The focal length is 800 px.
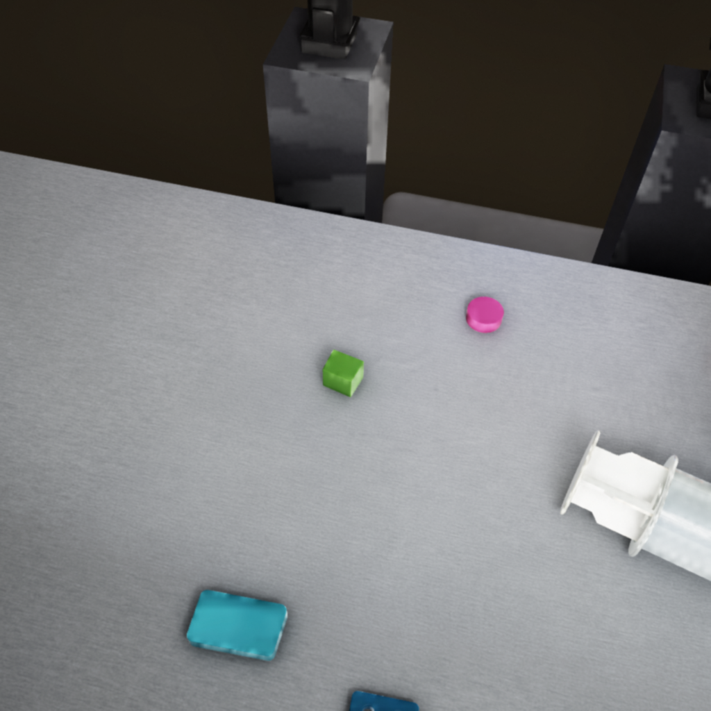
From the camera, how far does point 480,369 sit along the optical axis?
2.436ft

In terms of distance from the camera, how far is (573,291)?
2.628ft

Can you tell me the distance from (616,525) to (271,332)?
353 mm

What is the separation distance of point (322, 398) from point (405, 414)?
0.08 metres

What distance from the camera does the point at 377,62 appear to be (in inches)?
40.64

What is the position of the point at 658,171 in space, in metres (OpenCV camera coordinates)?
(0.380, -0.230, 1.003)

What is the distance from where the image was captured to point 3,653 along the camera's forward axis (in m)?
0.58

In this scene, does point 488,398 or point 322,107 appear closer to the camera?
point 488,398

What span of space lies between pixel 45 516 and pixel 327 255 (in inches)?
14.46

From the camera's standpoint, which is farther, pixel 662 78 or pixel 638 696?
pixel 662 78

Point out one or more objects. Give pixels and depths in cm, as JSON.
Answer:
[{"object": "syringe", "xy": [628, 503], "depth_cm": 59.8}, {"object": "green cube", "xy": [345, 369], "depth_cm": 70.9}, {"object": "teal block", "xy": [244, 614], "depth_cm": 59.1}, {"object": "magenta block", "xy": [478, 313], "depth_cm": 76.4}]

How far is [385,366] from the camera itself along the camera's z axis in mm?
743

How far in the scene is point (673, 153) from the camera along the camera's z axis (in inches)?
38.51

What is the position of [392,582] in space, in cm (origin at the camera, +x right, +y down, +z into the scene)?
(2.9, 17.6, 62.1)

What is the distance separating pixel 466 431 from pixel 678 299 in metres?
0.27

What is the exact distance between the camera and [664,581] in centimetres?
62.5

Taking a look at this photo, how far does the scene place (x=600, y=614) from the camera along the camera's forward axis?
23.97 inches

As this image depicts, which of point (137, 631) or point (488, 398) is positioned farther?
point (488, 398)
